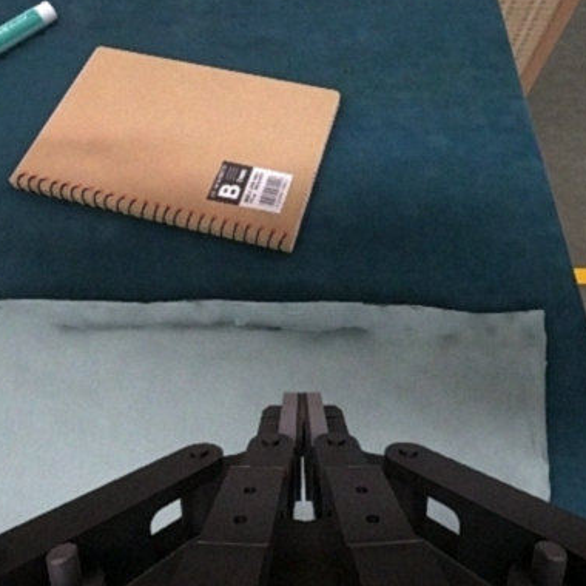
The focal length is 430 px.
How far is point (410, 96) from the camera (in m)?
0.351
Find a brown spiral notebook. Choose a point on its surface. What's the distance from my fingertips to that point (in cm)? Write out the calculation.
Where the fingertips would meet: pixel (302, 424), depth ≈ 15.4 cm
Brown spiral notebook: pixel (255, 144), depth ≈ 32.1 cm
Forward = object depth - fingertip depth = 32.1 - 15.4 = 16.7 cm
Right of the fingertips ≈ -3.4 cm
Down from the fingertips ≈ -18.1 cm
Total distance = √(forward² + right² + down²) = √(16.7² + (-3.4)² + (-18.1)²) = 24.9 cm
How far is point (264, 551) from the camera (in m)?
0.065
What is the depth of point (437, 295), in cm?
28.7
